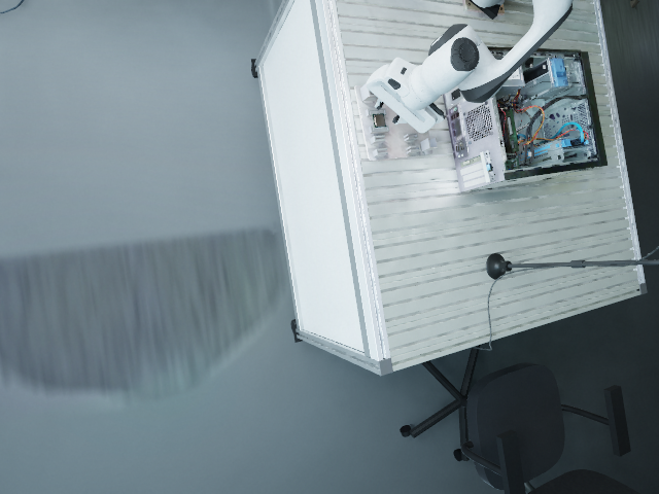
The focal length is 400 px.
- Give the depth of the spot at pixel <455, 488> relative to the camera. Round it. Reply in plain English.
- The spot at pixel <455, 488> appears at a camera distance of 2.1 m.
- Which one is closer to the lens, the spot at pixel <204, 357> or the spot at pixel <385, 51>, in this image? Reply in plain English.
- Checking the spot at pixel <204, 357> against the spot at pixel <385, 51>, the one with less depth is the spot at pixel <385, 51>.
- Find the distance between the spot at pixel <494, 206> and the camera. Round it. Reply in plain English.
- From the viewpoint of this photo, the spot at pixel <494, 206> is 1.3 m away.
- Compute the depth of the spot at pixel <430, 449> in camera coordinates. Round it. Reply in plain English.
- Along the camera's viewing axis, the spot at pixel <430, 449> is 2.1 m out.
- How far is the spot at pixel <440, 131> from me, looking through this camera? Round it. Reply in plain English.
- Measured from the camera, the spot at pixel <440, 131> is 1.2 m away.
